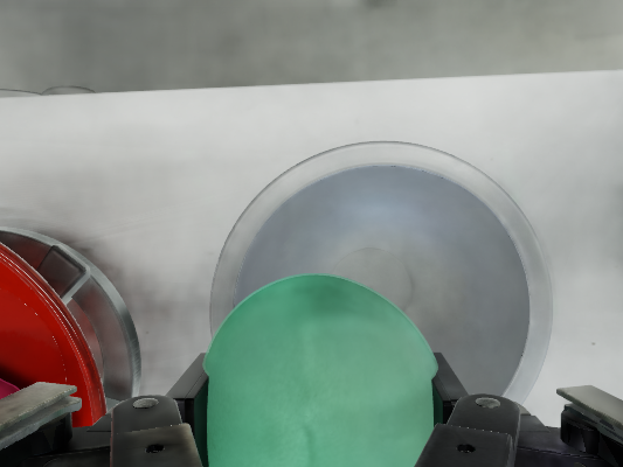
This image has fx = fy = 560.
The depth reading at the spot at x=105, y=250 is 26.4 cm.
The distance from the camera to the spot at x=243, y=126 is 25.8 cm.
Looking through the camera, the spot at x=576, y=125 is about 25.7 cm away.
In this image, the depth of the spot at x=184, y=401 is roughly 12.0 cm.
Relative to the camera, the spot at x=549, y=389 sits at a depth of 26.9 cm.
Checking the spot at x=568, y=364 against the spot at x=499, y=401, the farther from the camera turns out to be the spot at x=568, y=364.
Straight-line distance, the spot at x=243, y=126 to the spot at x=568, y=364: 19.4 cm.
